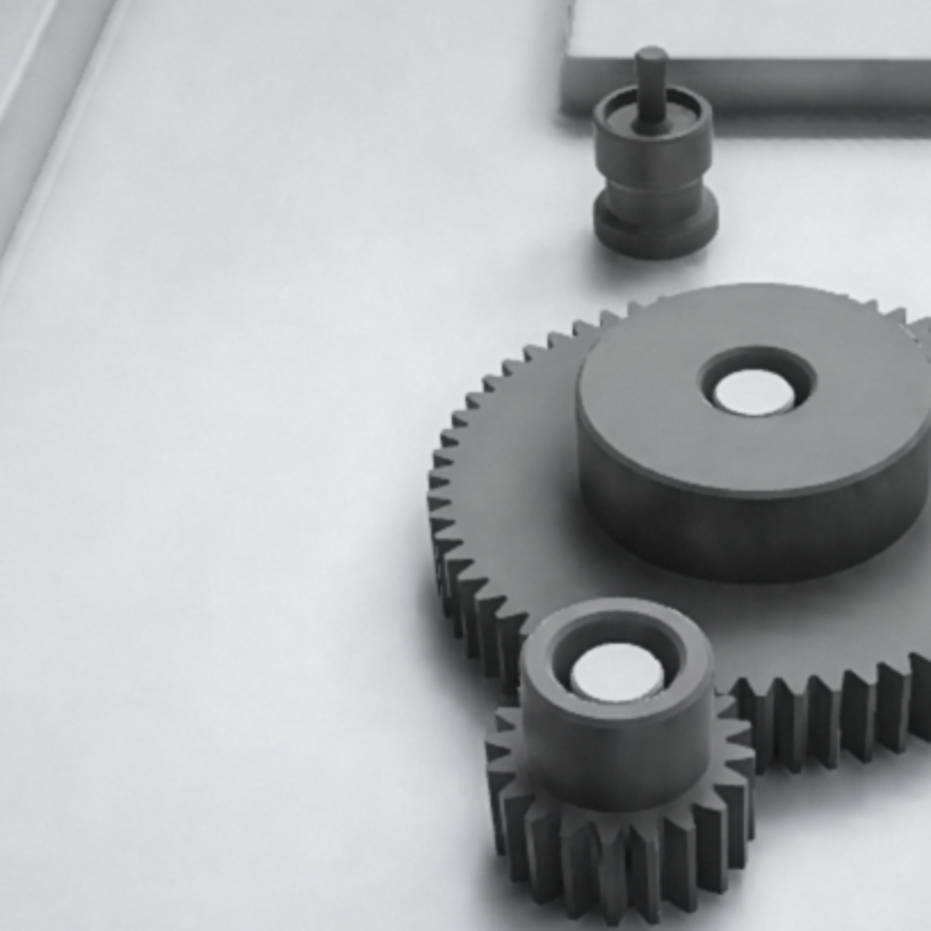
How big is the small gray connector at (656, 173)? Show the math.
Real span ≈ 2.4 cm
Edges: (656, 46), (656, 260)
Span in the image = 260 − 46 = 214 px
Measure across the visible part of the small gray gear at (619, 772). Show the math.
Real span ≈ 2.7 cm
Edges: (619, 598), (619, 923)
Span in the image = 923 − 598 = 325 px
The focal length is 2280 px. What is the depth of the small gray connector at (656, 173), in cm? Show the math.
Distance = focal length × real span / span in the image = 2280 × 2.4 / 214 = 25.6 cm
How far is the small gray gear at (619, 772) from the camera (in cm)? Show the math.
Distance = focal length × real span / span in the image = 2280 × 2.7 / 325 = 18.9 cm
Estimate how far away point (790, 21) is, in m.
0.285
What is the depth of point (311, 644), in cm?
21.7
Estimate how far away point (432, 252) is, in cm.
26.5
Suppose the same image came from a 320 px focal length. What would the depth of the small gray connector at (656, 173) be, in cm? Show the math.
Distance = focal length × real span / span in the image = 320 × 2.4 / 214 = 3.6 cm
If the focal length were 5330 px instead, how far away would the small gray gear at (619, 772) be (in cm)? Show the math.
Distance = focal length × real span / span in the image = 5330 × 2.7 / 325 = 44.3 cm
